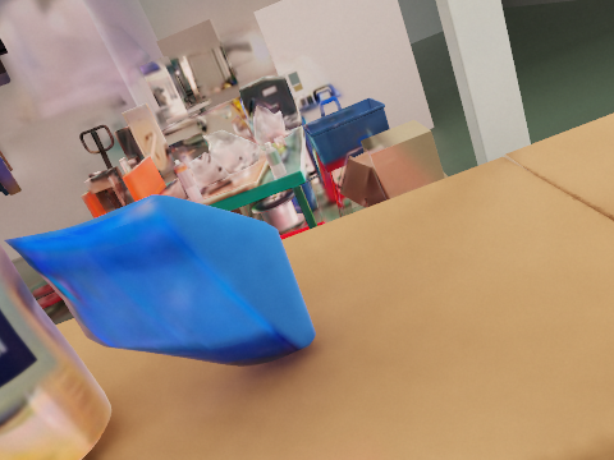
Prompt: Given the spot at pixel 603,139 and the blue bag near 251,288, return the one farther from the camera. Tell me briefly.
Response: The spot at pixel 603,139.

Prompt: Figure out the depth difference between the spot at pixel 604,146 and the closer spot at pixel 273,268
Answer in a sentence.
Response: The spot at pixel 604,146 is farther by 4.6 in.

Prompt: What's the depth of the spot at pixel 608,137 in this frame? Tell me briefly.
Response: 15.4 in or so.

Prompt: depth from camera for the spot at pixel 18,419
Tell me briefly.
Response: Depth: 10.0 in.

Prompt: How much distance separates the camera from the spot at pixel 516,151? Answer in a sentence.
Response: I'd estimate 17.2 in.

Prompt: Range to the spot at pixel 563,141? Tell me briefly.
Response: About 16.5 in from the camera.

Prompt: Estimate the distance that separates the blue bag near 251,288 and the spot at pixel 273,268. Tell me briefly.
Response: Somewhere around 0.6 in.

